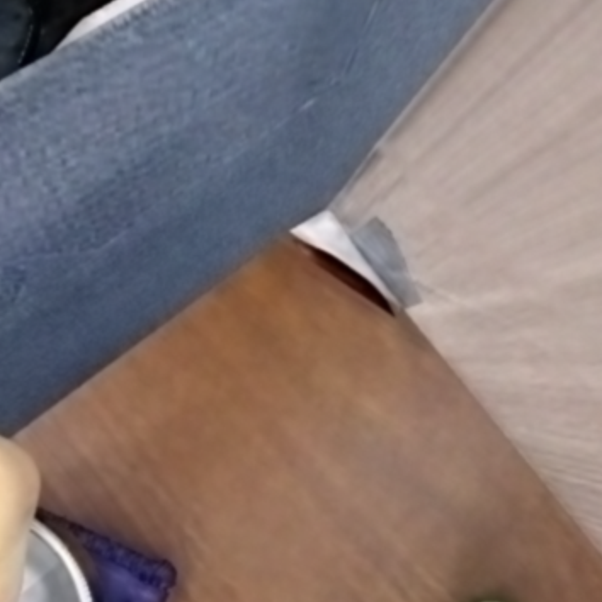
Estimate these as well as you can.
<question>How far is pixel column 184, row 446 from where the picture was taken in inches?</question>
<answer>6.8 in</answer>
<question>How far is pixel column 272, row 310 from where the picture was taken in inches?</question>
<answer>8.2 in</answer>
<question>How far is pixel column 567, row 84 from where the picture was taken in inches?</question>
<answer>5.0 in</answer>
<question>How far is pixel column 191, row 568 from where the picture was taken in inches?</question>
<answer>5.8 in</answer>
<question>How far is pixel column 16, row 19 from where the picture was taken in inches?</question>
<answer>9.1 in</answer>
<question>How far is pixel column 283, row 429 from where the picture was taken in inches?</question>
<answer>7.2 in</answer>
